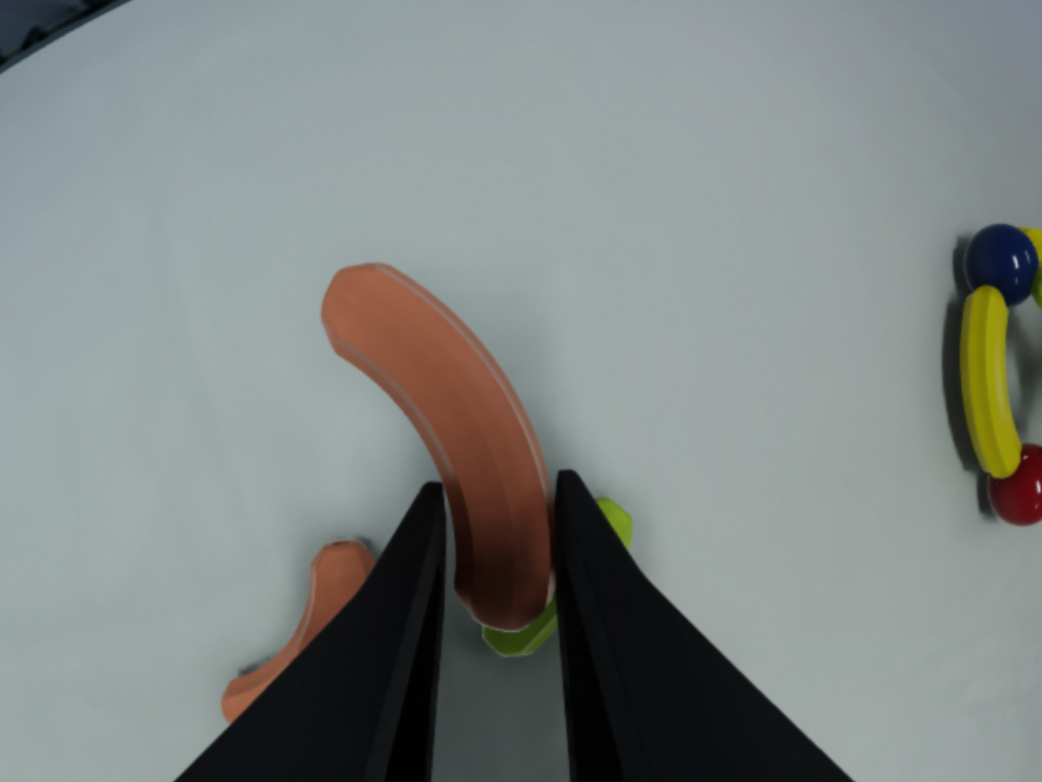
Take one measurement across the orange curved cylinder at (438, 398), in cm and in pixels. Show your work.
Real size ≈ 6.9 cm
Edges: (370, 263), (544, 608)
Size in pixels = √((544 − 370)² + (608 − 263)²) = 386 px
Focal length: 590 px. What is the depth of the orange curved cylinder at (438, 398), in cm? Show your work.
Depth = focal length × real size / size in pixels = 590 × 6.9 / 386 = 10.5 cm
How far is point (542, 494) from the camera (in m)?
0.103
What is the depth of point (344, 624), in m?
0.067
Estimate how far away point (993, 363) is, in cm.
16.5
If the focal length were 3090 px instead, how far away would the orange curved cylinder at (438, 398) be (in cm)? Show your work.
Depth = focal length × real size / size in pixels = 3090 × 6.9 / 386 = 55.2 cm
